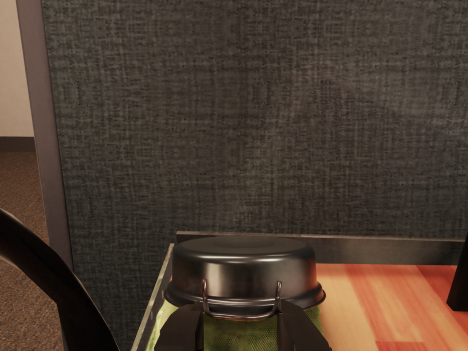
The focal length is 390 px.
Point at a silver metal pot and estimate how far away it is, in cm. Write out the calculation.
Pixel: (208, 266)
Edge pixels: (171, 278), (316, 278)
Size in the image = 316 - 171 = 145 px
Actual size ≈ 8.2 cm
Distance = focal length * actual size / size in the image = 390 * 8.2 / 145 = 22.1 cm
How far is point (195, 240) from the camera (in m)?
0.259
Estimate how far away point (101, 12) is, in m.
0.306
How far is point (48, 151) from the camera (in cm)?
33.2
